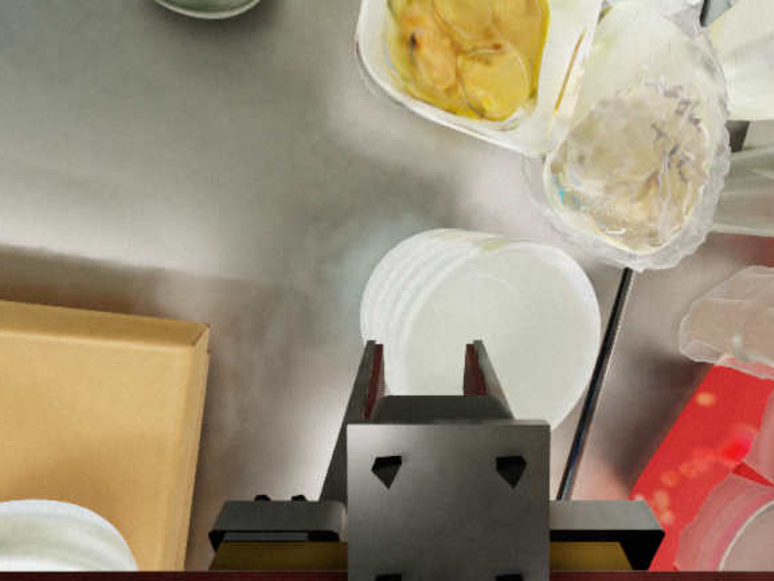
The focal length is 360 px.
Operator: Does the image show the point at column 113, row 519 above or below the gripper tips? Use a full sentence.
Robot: In the image, the point at column 113, row 519 is below the gripper tips.
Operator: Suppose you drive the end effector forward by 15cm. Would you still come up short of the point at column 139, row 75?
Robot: no
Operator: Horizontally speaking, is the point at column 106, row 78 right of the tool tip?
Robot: no
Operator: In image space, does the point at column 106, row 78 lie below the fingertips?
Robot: No.
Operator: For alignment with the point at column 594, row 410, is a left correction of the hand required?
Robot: no
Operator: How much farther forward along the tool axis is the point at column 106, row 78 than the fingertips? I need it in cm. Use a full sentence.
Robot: The fingertips would come level with the point at column 106, row 78 after a forward move of 10.9cm.
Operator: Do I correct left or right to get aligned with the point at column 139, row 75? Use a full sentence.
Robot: In this image, the point at column 139, row 75 sits on the gripper's left.
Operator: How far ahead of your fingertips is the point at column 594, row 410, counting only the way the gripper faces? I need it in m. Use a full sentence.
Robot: Depth-wise, along the approach, the point at column 594, row 410 lies in front of the fingers by 0.157m.
